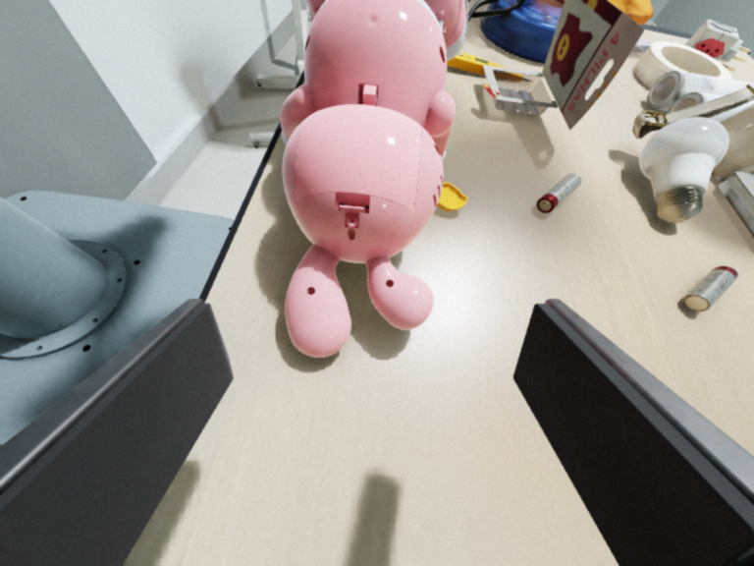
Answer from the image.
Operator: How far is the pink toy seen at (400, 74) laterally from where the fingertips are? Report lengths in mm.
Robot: 13 mm to the right or so.
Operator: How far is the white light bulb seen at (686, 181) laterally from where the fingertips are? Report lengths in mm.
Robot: 255 mm to the right or so.
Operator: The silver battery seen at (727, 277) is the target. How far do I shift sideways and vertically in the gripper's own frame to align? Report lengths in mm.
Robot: Go 259 mm to the right and 37 mm down.
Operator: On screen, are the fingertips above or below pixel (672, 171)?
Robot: In the image, the fingertips are below pixel (672, 171).
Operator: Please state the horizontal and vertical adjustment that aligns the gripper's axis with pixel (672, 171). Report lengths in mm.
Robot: The alignment correction needed for pixel (672, 171) in the gripper's own frame is 252 mm to the right and 29 mm up.
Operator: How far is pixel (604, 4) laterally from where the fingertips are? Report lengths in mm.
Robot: 185 mm to the right or so.
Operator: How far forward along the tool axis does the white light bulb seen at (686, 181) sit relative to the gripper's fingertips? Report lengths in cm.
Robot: Still 17.8 cm.
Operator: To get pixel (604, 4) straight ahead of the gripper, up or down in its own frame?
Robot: In the gripper frame, the vertical direction toward pixel (604, 4) is up.
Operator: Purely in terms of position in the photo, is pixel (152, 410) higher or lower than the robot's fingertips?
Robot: Pixel (152, 410) is lower in the photo.
